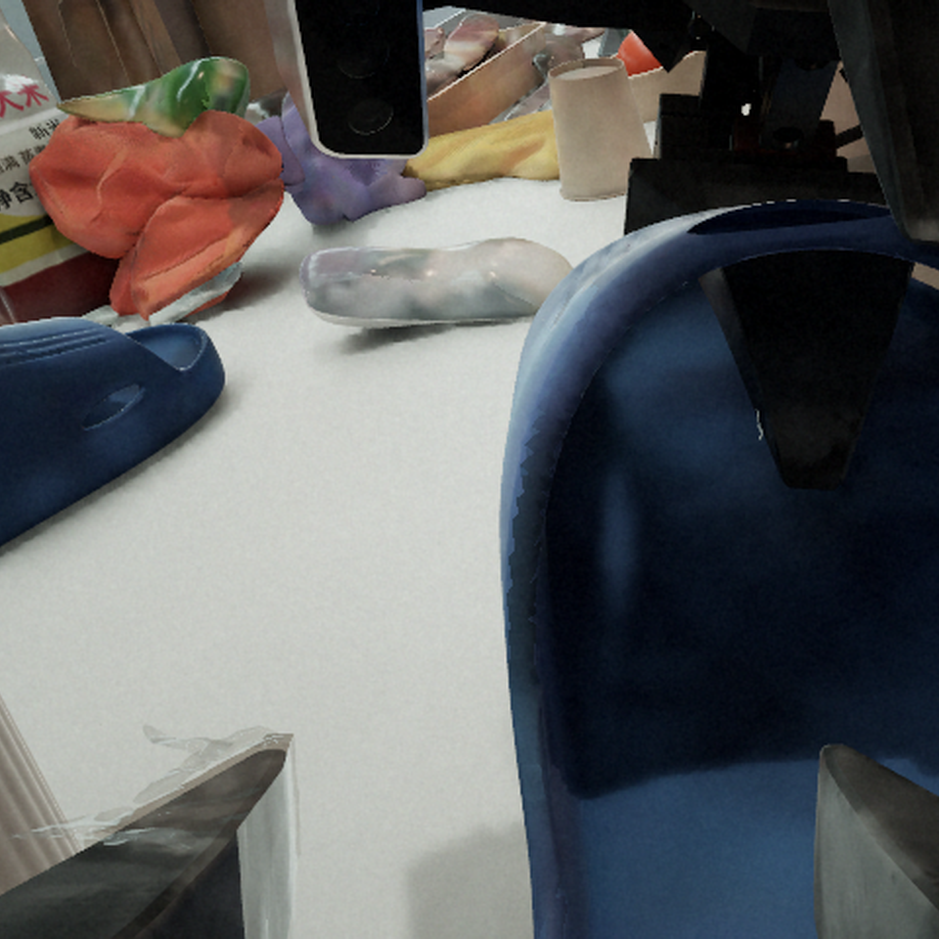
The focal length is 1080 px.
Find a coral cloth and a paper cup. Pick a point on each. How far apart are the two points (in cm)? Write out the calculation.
Coral cloth: at (151, 212), depth ≈ 77.1 cm
Paper cup: at (603, 149), depth ≈ 75.3 cm
Offset in the image plane ≈ 32.3 cm
Depth offset = 77.1 - 75.3 = 1.8 cm
Distance = √(offset in the image plane² + depth offset²) = √(32.3² + 1.8²) = 32.4 cm
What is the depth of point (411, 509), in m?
0.443
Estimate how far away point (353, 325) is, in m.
0.640
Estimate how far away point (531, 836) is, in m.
0.123
